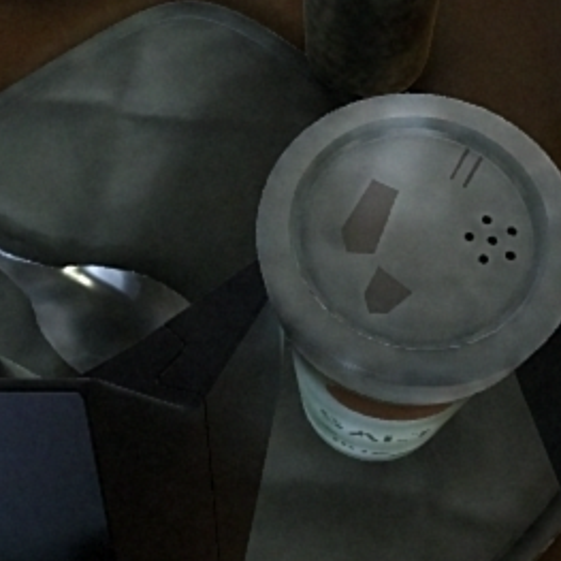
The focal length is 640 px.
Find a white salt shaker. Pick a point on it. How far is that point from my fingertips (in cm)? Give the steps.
Where the fingertips would meet: pixel (383, 285), depth ≈ 11.3 cm
White salt shaker: pixel (367, 233), depth ≈ 8.1 cm
Ahead = object depth - fingertip depth = 8.1 - 11.3 = -3.2 cm
Right of the fingertips ≈ -0.5 cm
Down from the fingertips ≈ -0.9 cm
Distance = √(ahead² + right² + down²) = √((-3.2)² + (-0.5)² + (-0.9)²) = 3.4 cm
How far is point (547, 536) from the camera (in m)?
0.154
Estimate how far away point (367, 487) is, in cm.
16.0
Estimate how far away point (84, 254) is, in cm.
18.9
